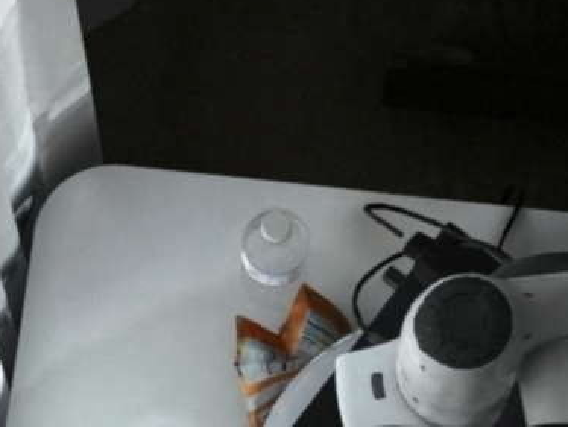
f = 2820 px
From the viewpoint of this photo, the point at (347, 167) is 11.8 ft away.
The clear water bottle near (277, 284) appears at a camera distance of 8.7 ft.
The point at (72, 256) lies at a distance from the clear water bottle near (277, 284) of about 0.8 ft.
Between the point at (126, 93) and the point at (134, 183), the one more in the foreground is the point at (134, 183).
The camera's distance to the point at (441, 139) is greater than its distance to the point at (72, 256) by 2.7 ft.
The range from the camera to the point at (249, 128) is 11.8 ft.
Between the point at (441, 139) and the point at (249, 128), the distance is 0.8 ft.
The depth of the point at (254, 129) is 11.8 ft.
